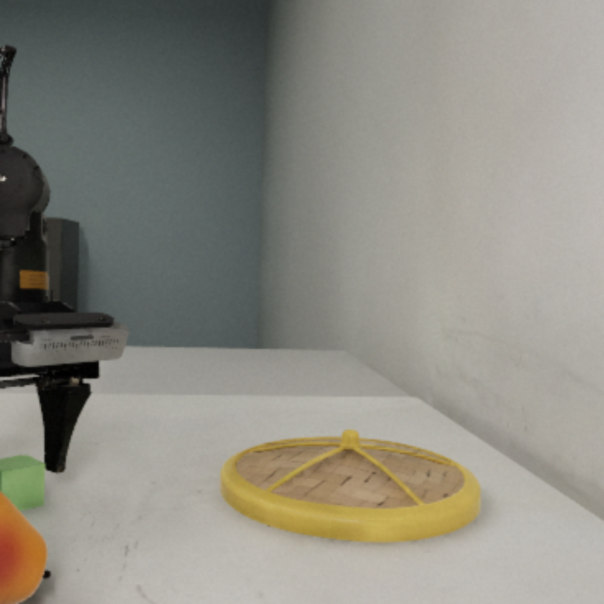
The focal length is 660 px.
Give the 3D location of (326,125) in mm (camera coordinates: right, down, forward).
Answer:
(73, -529, 1959)

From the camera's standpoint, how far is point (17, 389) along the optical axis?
3.291 feet

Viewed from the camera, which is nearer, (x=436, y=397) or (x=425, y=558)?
(x=425, y=558)

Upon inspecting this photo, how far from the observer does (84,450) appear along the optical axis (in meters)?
0.670

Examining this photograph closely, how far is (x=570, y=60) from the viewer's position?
61.9 cm

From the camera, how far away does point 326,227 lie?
191.7 centimetres

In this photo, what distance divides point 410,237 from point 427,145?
15.7cm

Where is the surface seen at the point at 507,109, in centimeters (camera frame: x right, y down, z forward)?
(23.2, -21.8, 74.8)

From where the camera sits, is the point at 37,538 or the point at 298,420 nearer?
the point at 37,538

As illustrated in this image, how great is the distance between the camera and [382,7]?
132.1 centimetres

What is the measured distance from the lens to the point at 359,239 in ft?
4.869

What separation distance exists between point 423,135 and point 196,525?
75.1 centimetres

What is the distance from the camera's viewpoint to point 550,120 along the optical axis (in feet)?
2.144

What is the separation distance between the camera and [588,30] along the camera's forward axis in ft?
1.936

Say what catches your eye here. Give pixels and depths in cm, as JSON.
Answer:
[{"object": "woven steamer lid", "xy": [384, 486], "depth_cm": 52.5}]

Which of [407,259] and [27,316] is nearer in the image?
[27,316]

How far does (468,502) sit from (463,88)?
1.896ft

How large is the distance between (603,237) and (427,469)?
0.810ft
